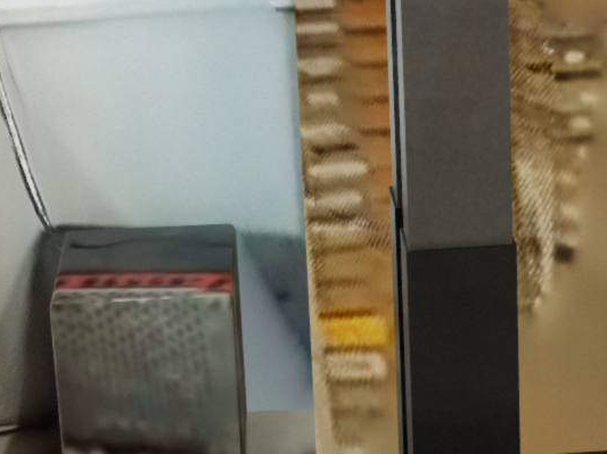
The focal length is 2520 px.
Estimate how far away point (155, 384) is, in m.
2.741
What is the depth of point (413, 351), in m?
1.849
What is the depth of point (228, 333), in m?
2.720
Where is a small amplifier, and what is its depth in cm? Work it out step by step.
Location: (113, 381)
Endpoints: (53, 347), (242, 338)
Span in the image = √((242 - 53)² + (347 - 338)²) = 189 px
Actual span ≈ 20.7 cm
Distance = focal length · actual span / span in the image = 2520 · 20.7 / 189 = 276.0 cm
